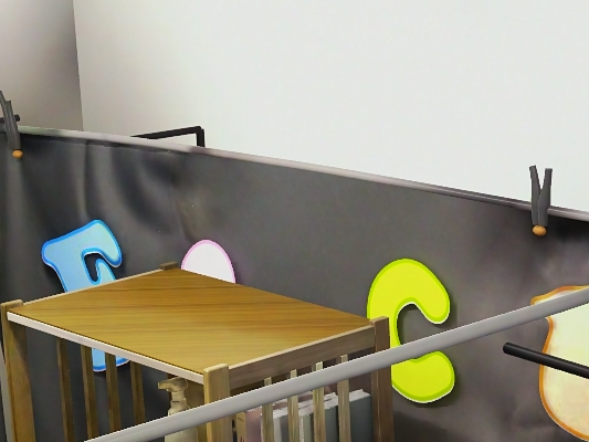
distance from the point at (267, 323) to the point at (524, 245), in m? No need to be exact. Return JSON.
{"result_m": 0.4}
I'd like the distance from the camera to the point at (533, 335). In m, please. No need to be exact. Return JSON.
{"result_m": 3.1}
From where this photo was taken, how far away is the point at (524, 245), in m? No need to be exact. Return JSON.
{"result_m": 3.1}
How far are the point at (586, 357) and the point at (296, 302) from each other, in m? No need to be exact. Return JSON.
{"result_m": 0.5}
The point at (102, 158) is how far from the point at (410, 228), in m? No need to be exact. Return JSON.
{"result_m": 0.8}
the point at (267, 323) further from lens than the point at (102, 158)
Return JSON.
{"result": false}
How far away does the point at (296, 302) sit from the point where this was shot, in m? No need to be exact. Return JSON.
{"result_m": 3.3}
